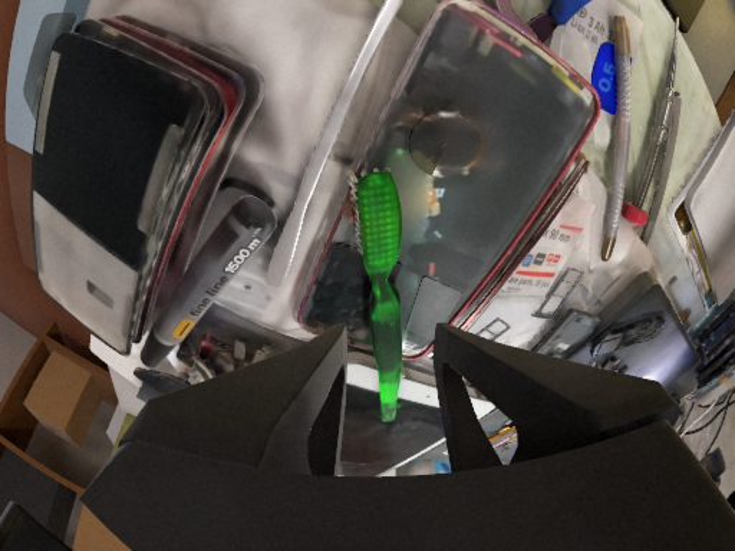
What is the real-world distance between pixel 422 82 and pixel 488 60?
1.00 inches

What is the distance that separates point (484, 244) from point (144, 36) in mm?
161

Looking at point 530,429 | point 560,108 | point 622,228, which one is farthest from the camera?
point 622,228

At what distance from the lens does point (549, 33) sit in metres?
0.090

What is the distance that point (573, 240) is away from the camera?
138 mm

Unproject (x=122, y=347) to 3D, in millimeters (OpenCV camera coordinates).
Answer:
(-138, 41, 139)

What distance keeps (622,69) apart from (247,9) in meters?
0.156

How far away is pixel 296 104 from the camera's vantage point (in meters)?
0.098

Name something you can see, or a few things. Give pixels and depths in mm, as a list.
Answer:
- grey marker pen (201,274): 119 mm
- green brush (384,228): 115 mm

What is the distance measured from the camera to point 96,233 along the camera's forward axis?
0.315 ft

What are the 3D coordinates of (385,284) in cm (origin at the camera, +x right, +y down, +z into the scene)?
(0.8, 0.4, 13.5)

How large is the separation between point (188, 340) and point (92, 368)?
38.23 inches

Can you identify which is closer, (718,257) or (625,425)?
(625,425)

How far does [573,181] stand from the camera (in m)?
0.111

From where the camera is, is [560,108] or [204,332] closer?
[560,108]

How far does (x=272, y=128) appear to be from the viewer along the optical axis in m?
0.104

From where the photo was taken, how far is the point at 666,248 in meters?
0.163

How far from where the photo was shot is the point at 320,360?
0.187 feet
